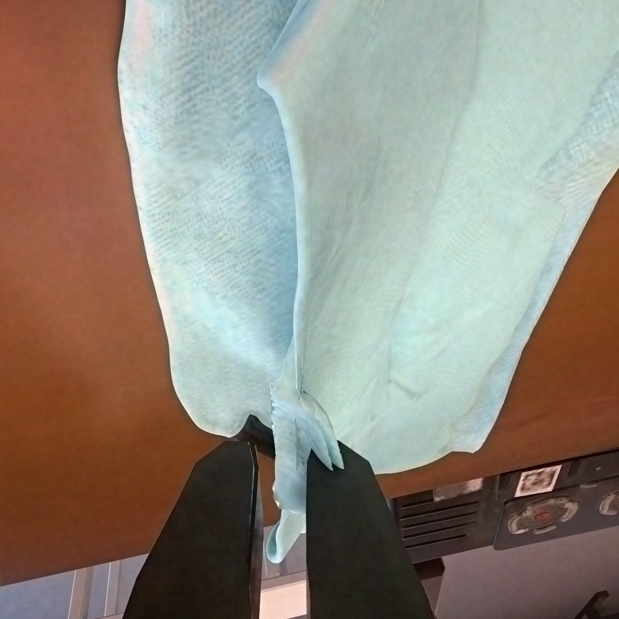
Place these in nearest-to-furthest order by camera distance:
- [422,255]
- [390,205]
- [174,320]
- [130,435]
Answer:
[390,205] < [422,255] < [174,320] < [130,435]

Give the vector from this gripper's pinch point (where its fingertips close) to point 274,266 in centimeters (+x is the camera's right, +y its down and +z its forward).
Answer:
(-0.6, -4.9, 5.6)

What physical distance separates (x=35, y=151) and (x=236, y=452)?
92 mm

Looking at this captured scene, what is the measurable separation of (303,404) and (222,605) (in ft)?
0.107

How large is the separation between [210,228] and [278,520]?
199 mm

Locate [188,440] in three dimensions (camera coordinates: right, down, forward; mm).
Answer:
(-53, 57, 220)

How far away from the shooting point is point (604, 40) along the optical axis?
0.122 m

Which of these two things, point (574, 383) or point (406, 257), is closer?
point (406, 257)

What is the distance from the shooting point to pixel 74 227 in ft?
0.468

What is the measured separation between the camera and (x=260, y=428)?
21.8cm

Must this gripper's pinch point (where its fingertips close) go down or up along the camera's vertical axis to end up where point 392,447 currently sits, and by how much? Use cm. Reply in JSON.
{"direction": "down", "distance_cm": 2.5}

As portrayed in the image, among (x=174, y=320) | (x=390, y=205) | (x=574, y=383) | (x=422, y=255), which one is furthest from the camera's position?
(x=574, y=383)

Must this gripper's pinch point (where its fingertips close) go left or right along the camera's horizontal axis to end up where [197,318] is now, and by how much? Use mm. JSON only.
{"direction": "left", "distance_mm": 33}

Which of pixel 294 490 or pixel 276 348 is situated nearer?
pixel 294 490

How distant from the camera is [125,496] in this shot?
0.242m

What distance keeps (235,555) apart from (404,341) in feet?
0.346

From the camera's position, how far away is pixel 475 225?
0.150 metres

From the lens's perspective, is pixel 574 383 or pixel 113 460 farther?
pixel 574 383

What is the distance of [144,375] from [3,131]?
95 millimetres

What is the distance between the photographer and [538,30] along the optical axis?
11.1cm

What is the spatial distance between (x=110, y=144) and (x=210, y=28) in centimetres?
4.0

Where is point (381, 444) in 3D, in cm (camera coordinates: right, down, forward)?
(3.1, 5.7, 21.7)

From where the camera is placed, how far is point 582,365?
23.5cm

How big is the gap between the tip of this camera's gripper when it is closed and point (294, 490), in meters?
0.005

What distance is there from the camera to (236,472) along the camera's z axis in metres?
0.090

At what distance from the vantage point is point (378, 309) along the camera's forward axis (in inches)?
4.67

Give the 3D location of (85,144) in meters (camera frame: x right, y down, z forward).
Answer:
(-0.056, -0.042, 0.128)
